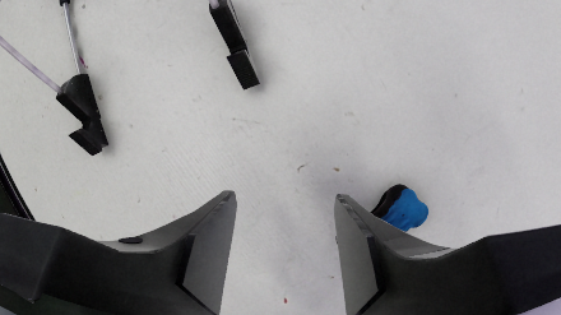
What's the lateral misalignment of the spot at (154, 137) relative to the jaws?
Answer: Approximately 11.4 cm left.
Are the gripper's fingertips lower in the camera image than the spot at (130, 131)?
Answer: Yep.
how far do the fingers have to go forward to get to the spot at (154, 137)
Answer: About 8.2 cm along the axis.
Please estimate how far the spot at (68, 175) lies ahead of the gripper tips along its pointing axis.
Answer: Looks like 6.1 cm.
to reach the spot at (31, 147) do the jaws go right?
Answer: nope
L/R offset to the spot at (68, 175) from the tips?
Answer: Estimate: 22.9 cm left.
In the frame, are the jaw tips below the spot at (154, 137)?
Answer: Yep.
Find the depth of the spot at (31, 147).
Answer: Roughly 24.1 cm.
